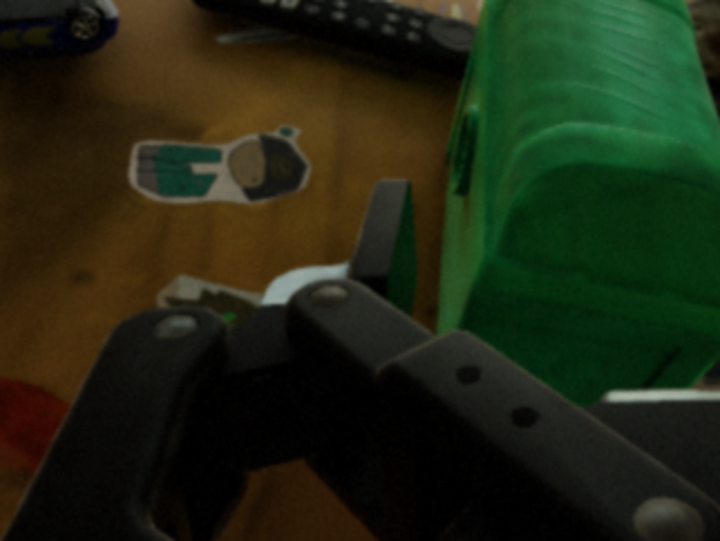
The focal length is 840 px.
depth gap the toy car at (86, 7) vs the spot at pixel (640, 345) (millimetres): 97
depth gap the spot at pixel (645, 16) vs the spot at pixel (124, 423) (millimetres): 153
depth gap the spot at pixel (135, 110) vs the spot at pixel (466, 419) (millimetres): 242
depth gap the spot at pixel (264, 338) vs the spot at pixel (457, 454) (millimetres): 32
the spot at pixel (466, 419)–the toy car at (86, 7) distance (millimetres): 282
